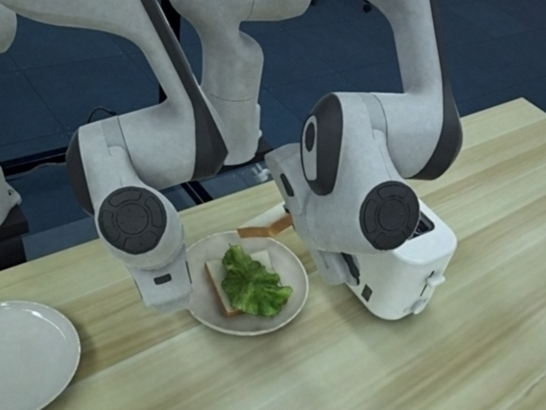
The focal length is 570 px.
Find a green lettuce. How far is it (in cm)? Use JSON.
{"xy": [246, 281], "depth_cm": 90.7}
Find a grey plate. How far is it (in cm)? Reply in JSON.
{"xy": [15, 339], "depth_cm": 79.8}
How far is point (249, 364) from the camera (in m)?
0.85
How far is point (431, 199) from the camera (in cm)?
124.4
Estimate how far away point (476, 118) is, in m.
1.54
